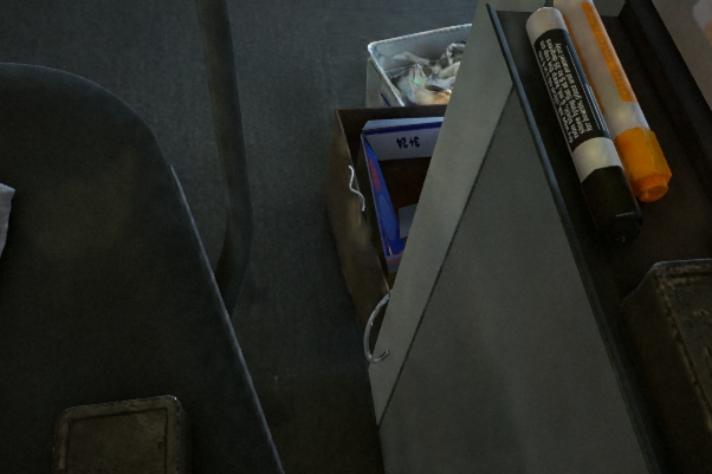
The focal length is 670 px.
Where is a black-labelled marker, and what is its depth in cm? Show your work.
Pixel: (549, 46)
Edges: (551, 101), (589, 86)
Apparent size = √((589 - 551)² + (101 - 86)²) = 41 px
Real size ≈ 1.6 cm
Distance = focal length · real size / apparent size = 670 · 1.6 / 41 = 26.1 cm
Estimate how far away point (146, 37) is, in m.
1.484
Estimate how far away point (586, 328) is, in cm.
40.2
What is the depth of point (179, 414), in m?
0.294
